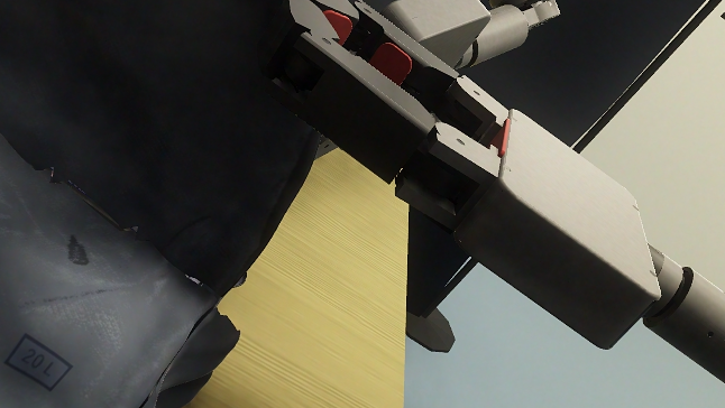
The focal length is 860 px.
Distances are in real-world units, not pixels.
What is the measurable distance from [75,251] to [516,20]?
0.542 m

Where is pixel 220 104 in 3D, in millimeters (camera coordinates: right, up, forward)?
(-95, 66, 579)

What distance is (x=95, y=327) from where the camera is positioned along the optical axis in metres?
0.546

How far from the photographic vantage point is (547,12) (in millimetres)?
942

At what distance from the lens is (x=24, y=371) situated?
1.666 ft

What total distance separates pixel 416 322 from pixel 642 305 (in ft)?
6.831

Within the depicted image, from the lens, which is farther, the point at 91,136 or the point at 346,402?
the point at 346,402

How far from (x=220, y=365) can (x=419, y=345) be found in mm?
1819

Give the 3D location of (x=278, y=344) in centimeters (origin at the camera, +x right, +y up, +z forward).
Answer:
(-7.4, -12.4, 76.3)

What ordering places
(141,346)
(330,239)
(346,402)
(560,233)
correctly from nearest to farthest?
1. (560,233)
2. (141,346)
3. (346,402)
4. (330,239)

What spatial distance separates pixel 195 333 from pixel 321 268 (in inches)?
12.52

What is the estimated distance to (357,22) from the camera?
591 mm

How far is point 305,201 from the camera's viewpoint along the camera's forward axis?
3.287 ft

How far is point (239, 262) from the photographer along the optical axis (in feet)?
1.979

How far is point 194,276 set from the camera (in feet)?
2.017

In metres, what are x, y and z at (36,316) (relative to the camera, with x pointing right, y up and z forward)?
(-0.196, -0.068, 0.525)

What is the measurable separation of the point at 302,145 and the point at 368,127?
107mm

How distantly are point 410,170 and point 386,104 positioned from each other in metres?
0.040

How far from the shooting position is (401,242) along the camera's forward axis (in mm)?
1078

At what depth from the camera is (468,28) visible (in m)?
0.788

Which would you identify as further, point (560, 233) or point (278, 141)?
point (278, 141)

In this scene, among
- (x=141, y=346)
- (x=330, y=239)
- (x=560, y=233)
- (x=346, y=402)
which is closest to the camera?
(x=560, y=233)

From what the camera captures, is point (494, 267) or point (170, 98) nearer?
point (494, 267)
